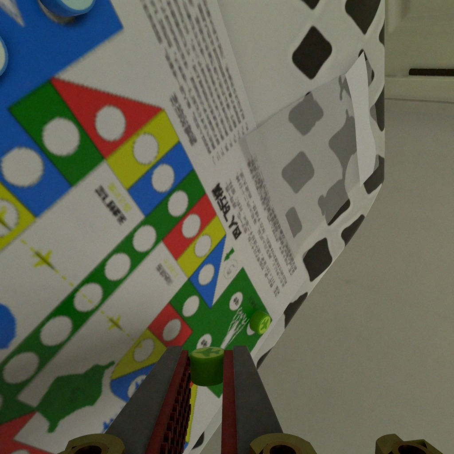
lateral gap from the gripper to the clear plastic packaging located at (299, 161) ... 1.8 inches right
the white paper strip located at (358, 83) left/right of gripper ... Right
the clear plastic packaging approach depth from the jaw tips ... 3.0 inches
gripper advance to level with the white paper strip ... 3.7 inches
vertical error from the gripper's centerline to the white paper strip, wrist view ... 5.3 inches up
